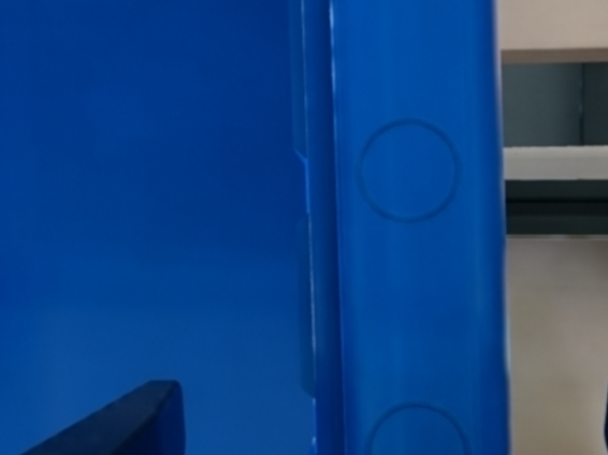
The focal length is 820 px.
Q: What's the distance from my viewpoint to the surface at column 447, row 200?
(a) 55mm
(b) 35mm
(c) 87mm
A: (c) 87mm
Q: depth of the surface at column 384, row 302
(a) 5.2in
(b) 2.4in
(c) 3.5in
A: (c) 3.5in
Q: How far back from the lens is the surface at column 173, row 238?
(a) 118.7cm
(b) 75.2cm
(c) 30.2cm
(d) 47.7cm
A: (c) 30.2cm
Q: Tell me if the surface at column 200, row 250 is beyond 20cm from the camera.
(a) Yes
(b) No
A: (a) Yes
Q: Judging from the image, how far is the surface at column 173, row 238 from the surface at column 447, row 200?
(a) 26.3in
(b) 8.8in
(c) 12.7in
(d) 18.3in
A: (b) 8.8in
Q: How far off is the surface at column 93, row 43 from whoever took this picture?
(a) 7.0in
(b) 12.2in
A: (b) 12.2in
